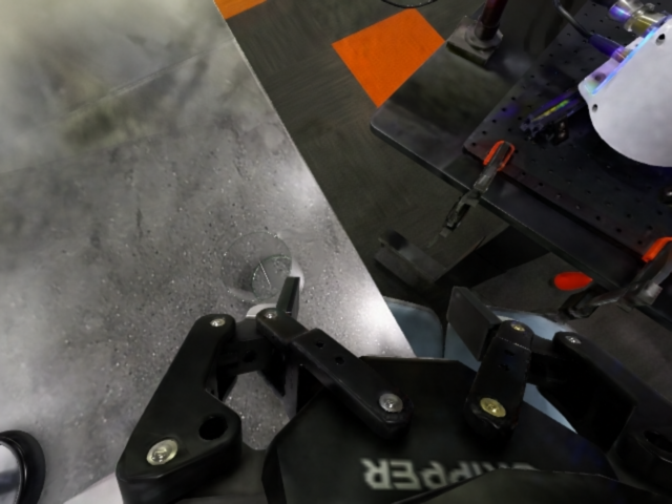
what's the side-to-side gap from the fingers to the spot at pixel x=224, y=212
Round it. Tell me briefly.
Looks like 19cm left.
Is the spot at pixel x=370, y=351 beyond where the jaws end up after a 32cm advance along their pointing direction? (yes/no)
No.
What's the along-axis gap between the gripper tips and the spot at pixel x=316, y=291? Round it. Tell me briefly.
20cm more.
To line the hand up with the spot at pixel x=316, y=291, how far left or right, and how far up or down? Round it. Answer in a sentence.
Go 4cm left and 10cm down.
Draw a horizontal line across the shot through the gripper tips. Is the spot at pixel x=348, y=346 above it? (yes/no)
No.
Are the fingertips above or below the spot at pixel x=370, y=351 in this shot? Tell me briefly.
The fingertips appear above the spot at pixel x=370, y=351 in the shot.
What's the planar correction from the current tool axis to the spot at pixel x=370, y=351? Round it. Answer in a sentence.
Move the gripper 3cm right and 16cm down.
